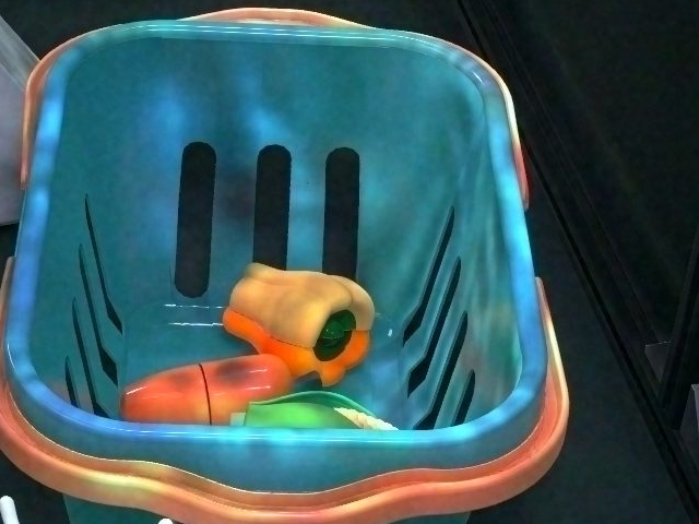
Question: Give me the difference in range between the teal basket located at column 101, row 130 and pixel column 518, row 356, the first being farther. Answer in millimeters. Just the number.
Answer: 134

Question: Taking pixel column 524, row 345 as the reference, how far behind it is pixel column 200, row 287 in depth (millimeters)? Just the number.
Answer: 214

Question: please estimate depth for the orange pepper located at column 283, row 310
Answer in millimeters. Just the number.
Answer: 759

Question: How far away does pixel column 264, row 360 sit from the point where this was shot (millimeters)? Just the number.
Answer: 744

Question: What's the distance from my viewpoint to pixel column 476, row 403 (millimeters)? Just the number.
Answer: 671

